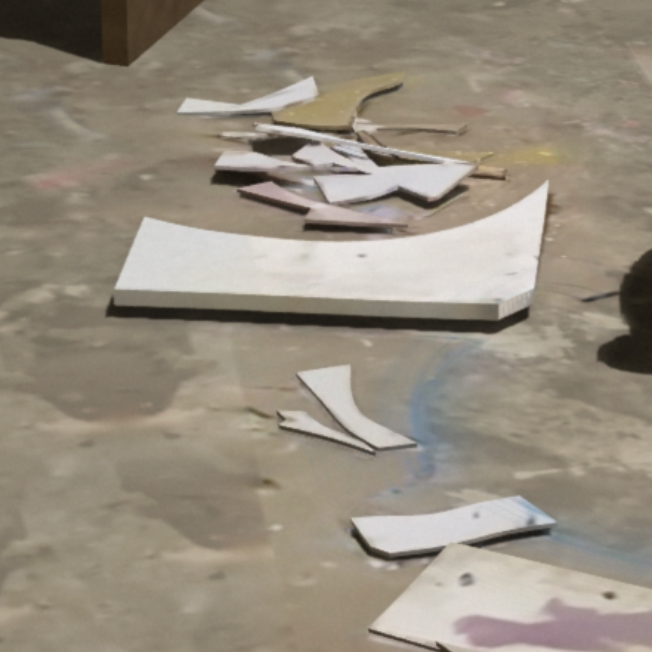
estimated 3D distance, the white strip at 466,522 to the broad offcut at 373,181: 1.8 feet
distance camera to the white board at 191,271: 8.4 feet
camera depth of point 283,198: 8.9 feet
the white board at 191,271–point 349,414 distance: 0.7 feet
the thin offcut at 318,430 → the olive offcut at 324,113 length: 1.8 feet
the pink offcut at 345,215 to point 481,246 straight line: 0.4 feet
